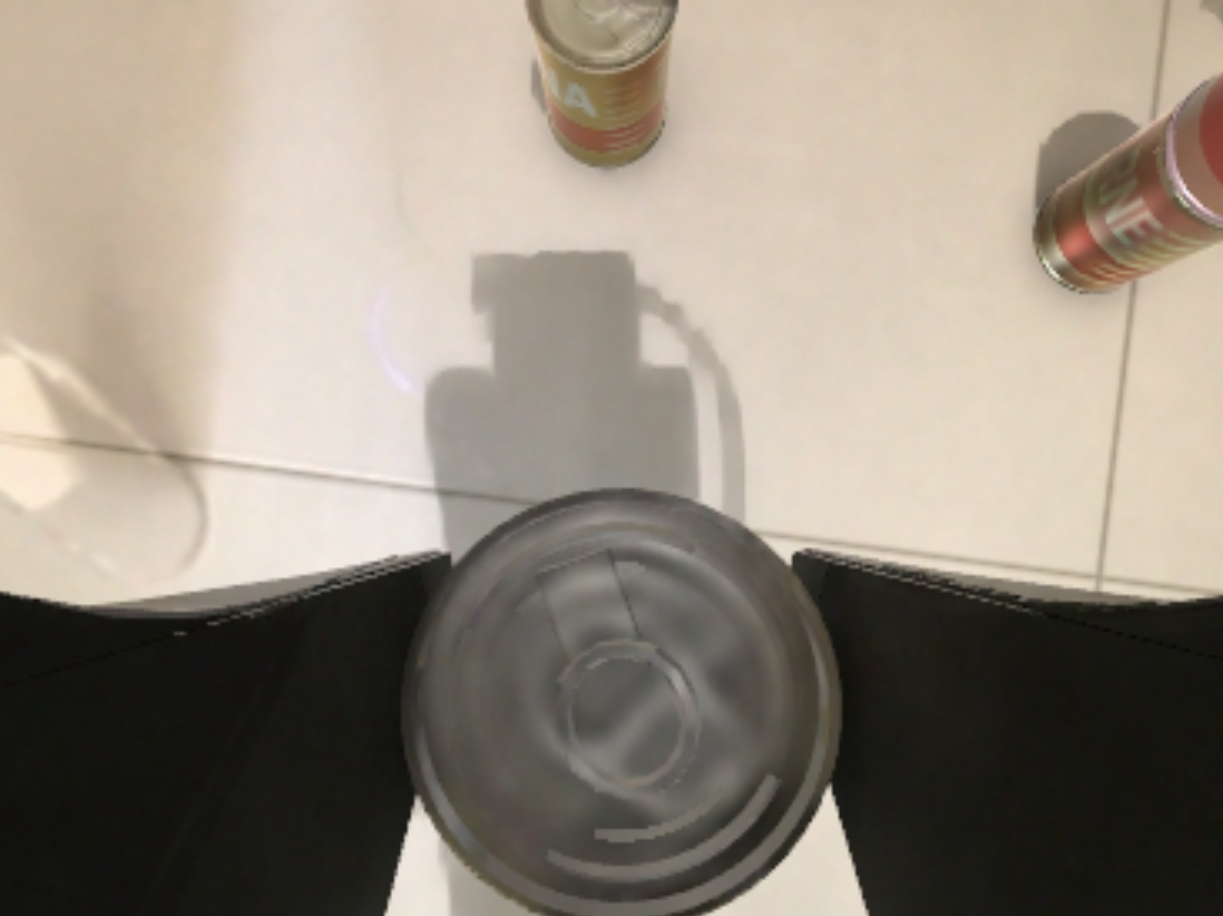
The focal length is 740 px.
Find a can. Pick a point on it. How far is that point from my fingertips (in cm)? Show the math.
Where the fingertips would meet: pixel (620, 541), depth ≈ 11.4 cm
Can: pixel (1134, 195), depth ≈ 27.1 cm
Forward = object depth - fingertip depth = 27.1 - 11.4 = 15.7 cm
Right of the fingertips ≈ 18.8 cm
Down from the fingertips ≈ -11.3 cm
Distance = √(forward² + right² + down²) = √(15.7² + 18.8² + (-11.3)²) = 27.0 cm
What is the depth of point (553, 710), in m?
0.093
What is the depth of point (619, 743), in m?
0.094
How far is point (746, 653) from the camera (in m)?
0.094
